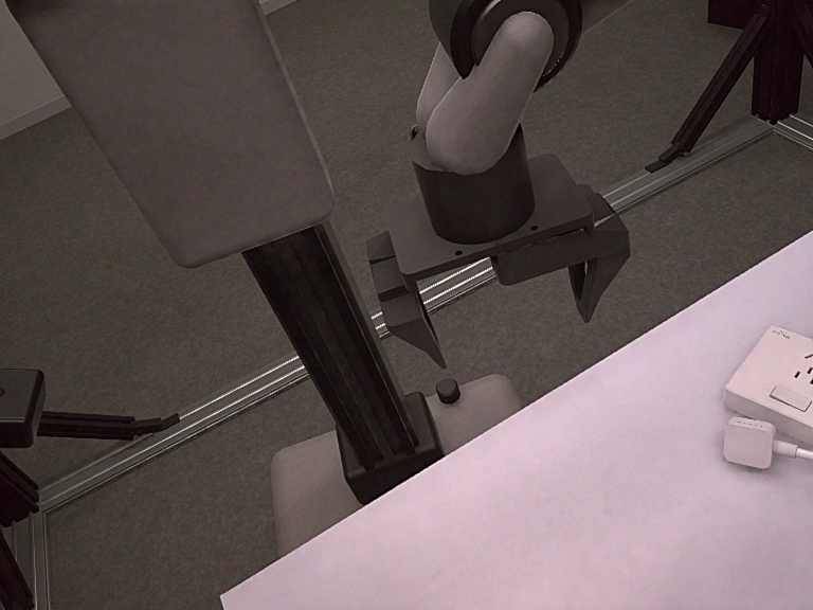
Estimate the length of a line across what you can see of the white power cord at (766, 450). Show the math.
Physical size ≈ 3.7 cm
Edges: (763, 469), (772, 424)
Apparent size = sqrt((772 - 763)^2 + (469 - 424)^2) = 46 px
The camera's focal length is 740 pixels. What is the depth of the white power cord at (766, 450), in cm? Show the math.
Depth = focal length * physical size / apparent size = 740 * 3.7 / 46 = 59.5 cm
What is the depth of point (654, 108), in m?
2.130
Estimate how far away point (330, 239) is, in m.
0.890
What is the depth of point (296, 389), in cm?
171.9
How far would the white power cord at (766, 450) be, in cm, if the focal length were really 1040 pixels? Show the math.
Depth = focal length * physical size / apparent size = 1040 * 3.7 / 46 = 83.7 cm
